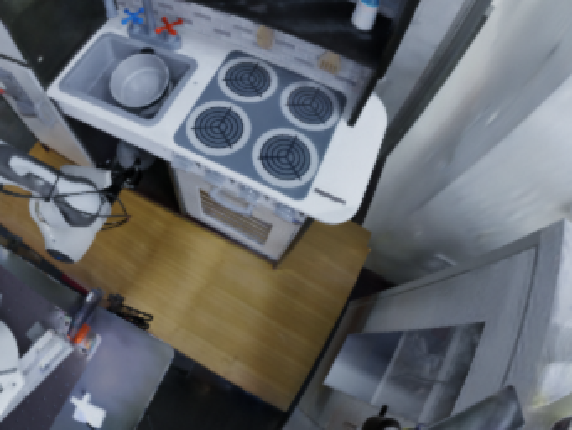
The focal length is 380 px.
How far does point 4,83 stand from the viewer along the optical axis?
2.040 ft

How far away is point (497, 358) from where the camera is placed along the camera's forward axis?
0.489 metres

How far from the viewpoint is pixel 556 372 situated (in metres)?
0.368

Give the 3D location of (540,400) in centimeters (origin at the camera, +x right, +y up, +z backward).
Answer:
(33.9, -22.5, -36.6)

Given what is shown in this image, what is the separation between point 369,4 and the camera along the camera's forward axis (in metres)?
0.470

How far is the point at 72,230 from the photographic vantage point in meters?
0.703

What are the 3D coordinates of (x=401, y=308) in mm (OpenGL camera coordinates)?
(316, -242, -956)

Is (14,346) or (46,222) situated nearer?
(14,346)

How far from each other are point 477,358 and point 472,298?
0.462 ft

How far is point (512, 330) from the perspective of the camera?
19.32 inches

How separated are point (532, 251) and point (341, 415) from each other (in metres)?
0.640

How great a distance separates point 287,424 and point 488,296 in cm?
96.6

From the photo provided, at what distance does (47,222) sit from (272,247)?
541 mm

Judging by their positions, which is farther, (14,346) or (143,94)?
(143,94)

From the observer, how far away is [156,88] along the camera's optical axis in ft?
2.387

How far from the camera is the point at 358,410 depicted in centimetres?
83.3

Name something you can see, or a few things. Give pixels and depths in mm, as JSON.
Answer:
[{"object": "grey pan", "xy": [153, 81], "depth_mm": 729}]
